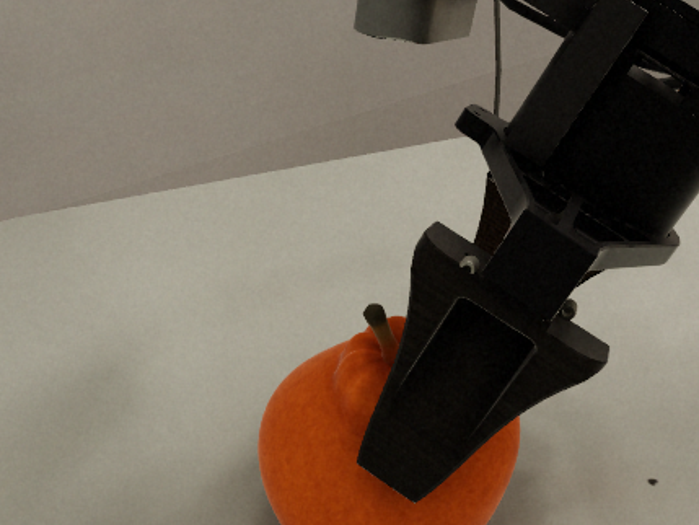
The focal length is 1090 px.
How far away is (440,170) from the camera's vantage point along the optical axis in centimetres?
58.2

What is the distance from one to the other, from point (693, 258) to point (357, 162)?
7.19 inches

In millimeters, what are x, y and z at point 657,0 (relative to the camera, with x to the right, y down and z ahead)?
(84, -71, 304)

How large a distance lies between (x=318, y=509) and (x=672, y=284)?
0.751 ft

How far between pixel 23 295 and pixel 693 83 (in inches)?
12.63

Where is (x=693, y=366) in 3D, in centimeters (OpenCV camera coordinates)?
(13.7, 4.1, 44.3)

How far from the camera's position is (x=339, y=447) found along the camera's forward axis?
0.329 metres

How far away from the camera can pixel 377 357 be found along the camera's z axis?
32.7cm

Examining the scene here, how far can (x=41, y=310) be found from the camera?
0.488 metres

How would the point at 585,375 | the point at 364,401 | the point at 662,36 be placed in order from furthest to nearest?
the point at 364,401 > the point at 662,36 > the point at 585,375

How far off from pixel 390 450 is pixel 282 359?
15.5 centimetres

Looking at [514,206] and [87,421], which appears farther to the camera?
[87,421]

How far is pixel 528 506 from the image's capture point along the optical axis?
15.07 inches

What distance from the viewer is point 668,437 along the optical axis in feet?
1.343

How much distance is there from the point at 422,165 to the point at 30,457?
0.888ft

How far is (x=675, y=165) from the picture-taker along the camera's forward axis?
0.990ft

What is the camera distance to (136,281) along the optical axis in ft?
1.658

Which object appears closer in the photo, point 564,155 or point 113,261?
point 564,155

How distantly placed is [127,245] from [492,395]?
0.283 meters

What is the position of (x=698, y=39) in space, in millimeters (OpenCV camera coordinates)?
(90, -57, 288)

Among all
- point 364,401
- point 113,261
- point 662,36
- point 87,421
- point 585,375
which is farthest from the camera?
point 113,261

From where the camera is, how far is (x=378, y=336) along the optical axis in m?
0.317

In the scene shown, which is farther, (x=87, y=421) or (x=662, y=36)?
(x=87, y=421)
